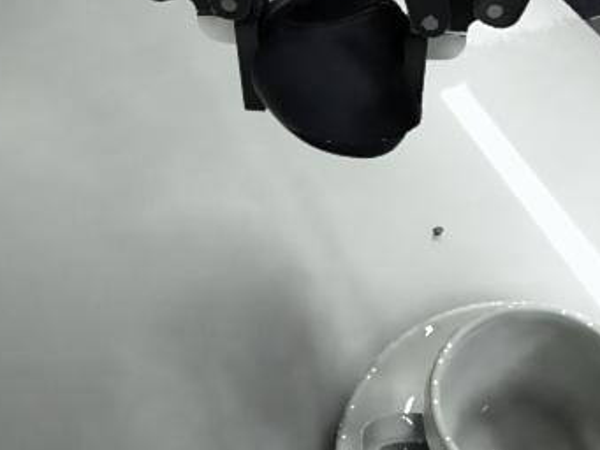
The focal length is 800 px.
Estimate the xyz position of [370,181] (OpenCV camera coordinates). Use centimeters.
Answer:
(3.2, -1.9, 35.7)

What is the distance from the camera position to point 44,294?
33.1 cm

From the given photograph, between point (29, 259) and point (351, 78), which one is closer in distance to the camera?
point (351, 78)

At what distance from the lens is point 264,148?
37.6 cm

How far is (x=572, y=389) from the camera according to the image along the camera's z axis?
9.92 inches

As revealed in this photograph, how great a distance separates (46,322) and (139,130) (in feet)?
0.349

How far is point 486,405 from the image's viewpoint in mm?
266

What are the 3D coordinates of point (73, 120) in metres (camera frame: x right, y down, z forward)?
(-0.104, -0.050, 0.396)

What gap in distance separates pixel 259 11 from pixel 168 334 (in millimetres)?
129

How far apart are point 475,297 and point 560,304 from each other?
0.110 ft

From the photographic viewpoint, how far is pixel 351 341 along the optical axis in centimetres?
30.4

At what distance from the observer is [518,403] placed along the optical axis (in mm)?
266

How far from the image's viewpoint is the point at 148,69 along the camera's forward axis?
0.418 m

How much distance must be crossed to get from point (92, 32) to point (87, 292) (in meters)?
0.171

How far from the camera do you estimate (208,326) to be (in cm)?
31.5
